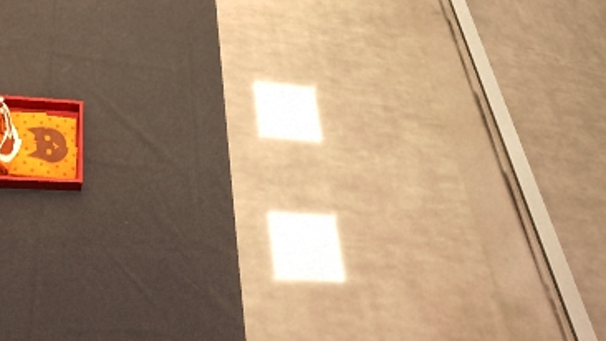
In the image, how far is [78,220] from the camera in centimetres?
141.3

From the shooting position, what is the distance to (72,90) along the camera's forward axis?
1585 mm

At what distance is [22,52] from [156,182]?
48.7cm

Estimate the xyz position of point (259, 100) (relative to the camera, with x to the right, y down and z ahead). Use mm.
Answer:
(-198, -315, 2967)

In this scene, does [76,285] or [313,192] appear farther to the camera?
[313,192]

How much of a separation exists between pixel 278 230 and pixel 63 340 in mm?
1425

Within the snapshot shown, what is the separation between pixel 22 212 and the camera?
1.38 metres

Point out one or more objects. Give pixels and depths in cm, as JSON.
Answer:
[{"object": "box", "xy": [60, 105], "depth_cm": 151.7}]

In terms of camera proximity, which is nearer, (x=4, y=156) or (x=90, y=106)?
(x=4, y=156)

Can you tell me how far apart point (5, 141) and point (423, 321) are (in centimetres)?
181.2

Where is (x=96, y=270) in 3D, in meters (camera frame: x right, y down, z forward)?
(-0.437, 0.213, 1.370)

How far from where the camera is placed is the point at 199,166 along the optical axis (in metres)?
1.60

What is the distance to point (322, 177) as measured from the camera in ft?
9.38

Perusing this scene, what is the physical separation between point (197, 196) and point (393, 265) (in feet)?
4.53

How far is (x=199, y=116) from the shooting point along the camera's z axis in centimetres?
168.1

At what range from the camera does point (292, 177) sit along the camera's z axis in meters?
2.81

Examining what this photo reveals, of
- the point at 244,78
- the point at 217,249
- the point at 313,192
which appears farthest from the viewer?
the point at 244,78

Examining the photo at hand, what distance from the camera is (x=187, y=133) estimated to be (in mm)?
1641
